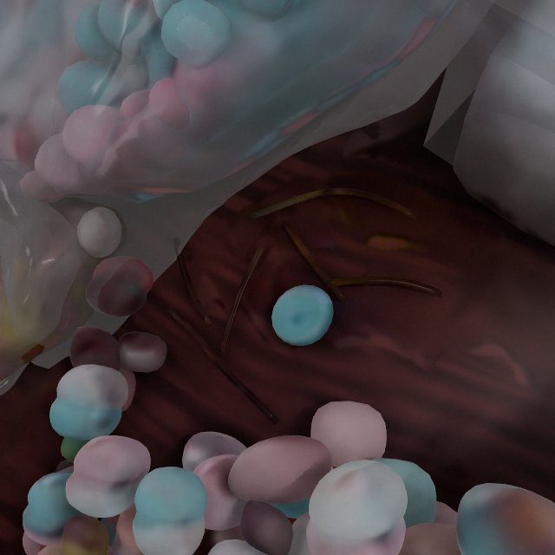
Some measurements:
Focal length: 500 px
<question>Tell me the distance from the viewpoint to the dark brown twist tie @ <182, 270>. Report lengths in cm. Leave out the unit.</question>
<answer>24.2</answer>
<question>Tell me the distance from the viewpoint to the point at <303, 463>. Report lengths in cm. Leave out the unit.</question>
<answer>15.1</answer>
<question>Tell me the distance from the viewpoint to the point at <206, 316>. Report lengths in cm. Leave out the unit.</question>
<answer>23.6</answer>
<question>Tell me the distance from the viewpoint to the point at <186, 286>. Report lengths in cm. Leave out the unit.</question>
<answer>24.0</answer>
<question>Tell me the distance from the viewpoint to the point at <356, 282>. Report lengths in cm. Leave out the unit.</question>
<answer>23.1</answer>
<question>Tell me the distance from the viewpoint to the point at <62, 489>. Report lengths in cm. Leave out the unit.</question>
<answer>18.0</answer>
